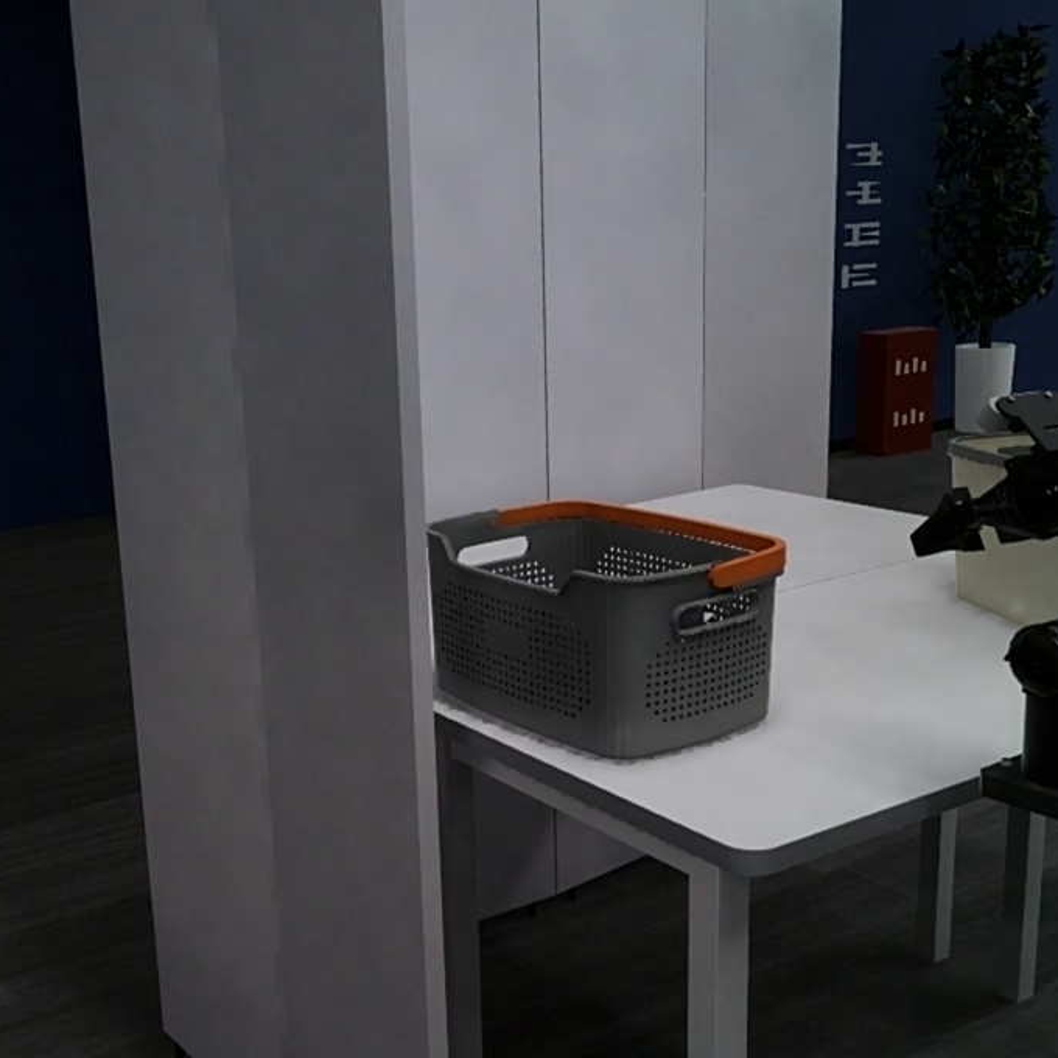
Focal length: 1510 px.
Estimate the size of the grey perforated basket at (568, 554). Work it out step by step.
Actual size ~ 37.5 cm
Opposite edges: (431, 608), (771, 651)
Size in pixels = sqrt((771 - 431)**2 + (651 - 608)**2) = 343 px
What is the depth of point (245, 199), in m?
1.738
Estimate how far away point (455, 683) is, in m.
1.719
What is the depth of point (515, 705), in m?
1.621
